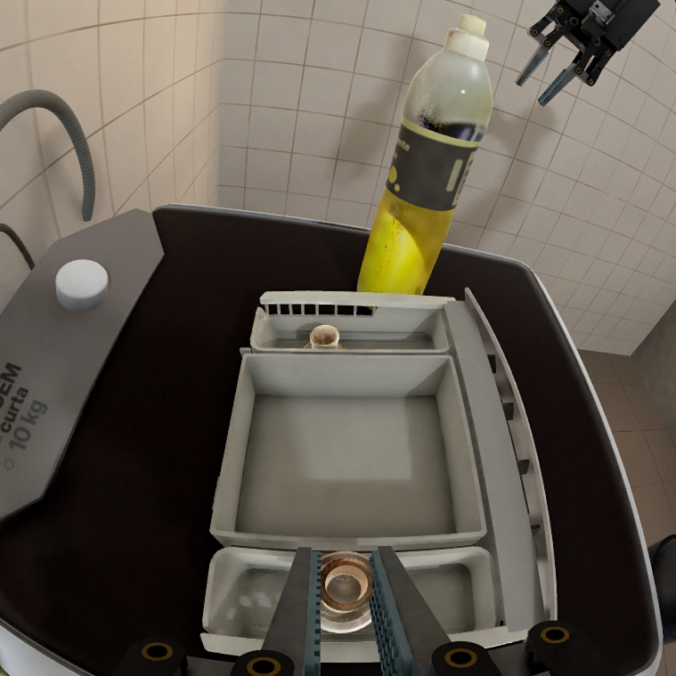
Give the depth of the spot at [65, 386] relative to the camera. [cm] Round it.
22
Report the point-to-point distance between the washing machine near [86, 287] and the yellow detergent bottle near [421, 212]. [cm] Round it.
25
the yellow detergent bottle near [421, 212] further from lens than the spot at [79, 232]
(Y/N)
N
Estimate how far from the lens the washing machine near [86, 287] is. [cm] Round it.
25
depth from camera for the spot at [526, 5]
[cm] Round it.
80
